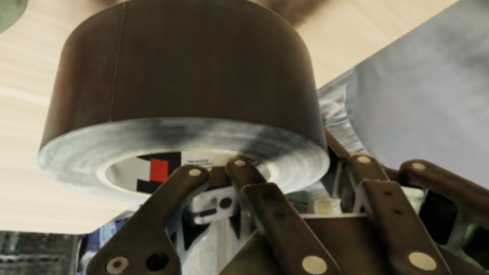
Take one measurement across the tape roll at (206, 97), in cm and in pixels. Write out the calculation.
Real span ≈ 9.9 cm
Edge pixels: (49, 105), (316, 86)
Apparent span = √((316 - 49)² + (105 - 86)²) = 268 px
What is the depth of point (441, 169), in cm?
11.7
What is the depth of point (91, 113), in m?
0.096
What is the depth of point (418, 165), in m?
0.119
